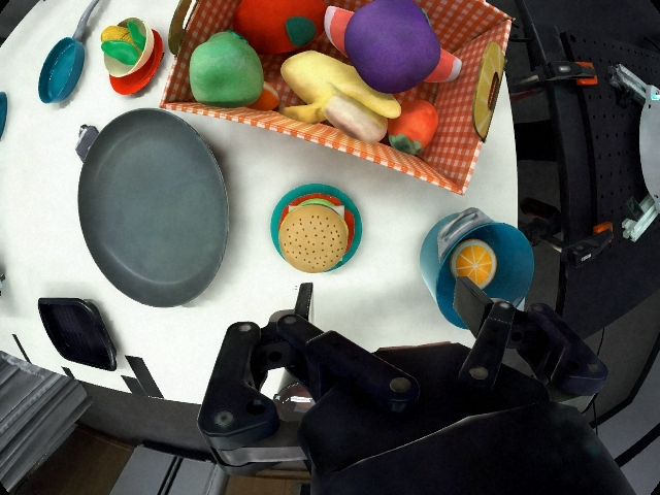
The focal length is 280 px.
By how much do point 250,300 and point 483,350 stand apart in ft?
1.00

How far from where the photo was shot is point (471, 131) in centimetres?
19.3

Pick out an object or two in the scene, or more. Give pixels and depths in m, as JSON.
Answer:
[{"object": "large grey pan", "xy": [143, 168], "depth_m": 0.288}, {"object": "toy hamburger", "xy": [308, 227], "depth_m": 0.243}, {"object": "yellow plush banana", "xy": [333, 93], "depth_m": 0.212}, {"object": "red orange plush fruit", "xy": [421, 126], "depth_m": 0.216}, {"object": "purple plush fruit", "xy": [386, 64], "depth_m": 0.161}, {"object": "green plush pear", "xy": [226, 72], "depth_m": 0.166}]

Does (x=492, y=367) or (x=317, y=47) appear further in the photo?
(x=317, y=47)

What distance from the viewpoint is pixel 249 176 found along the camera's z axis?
0.972 ft

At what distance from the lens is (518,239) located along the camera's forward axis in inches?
9.55

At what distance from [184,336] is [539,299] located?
1.56m

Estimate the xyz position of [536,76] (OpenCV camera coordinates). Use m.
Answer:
(0.230, -0.190, 0.208)

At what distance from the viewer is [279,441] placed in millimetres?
65

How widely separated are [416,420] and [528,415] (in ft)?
0.12

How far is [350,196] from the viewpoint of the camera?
0.982 feet

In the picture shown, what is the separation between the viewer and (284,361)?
0.11m

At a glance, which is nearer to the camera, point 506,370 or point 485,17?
point 506,370

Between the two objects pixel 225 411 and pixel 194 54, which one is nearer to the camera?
pixel 225 411

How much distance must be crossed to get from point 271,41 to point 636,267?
627mm

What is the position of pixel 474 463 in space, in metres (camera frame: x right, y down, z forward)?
(0.022, 0.032, 0.029)

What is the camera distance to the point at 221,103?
19.2cm

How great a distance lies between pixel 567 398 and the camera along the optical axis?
6.1cm
